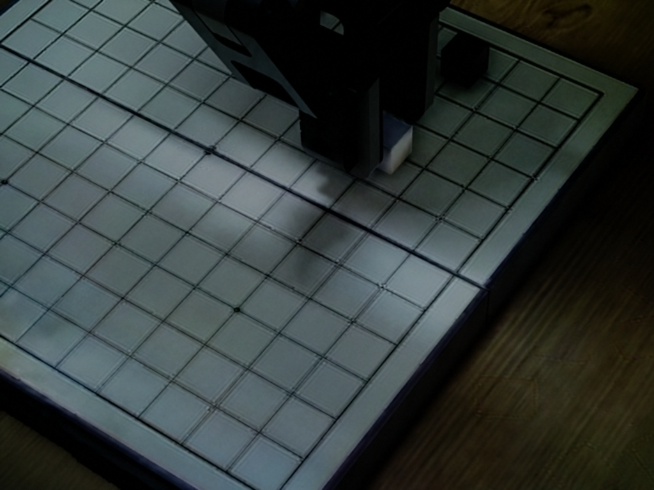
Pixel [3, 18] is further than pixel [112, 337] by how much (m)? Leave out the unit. 0.08
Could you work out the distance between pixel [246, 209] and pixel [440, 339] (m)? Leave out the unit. 0.07
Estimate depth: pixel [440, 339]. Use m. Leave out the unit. 0.39
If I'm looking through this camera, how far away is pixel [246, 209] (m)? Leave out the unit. 0.43
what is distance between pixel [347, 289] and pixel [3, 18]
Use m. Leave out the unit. 0.16
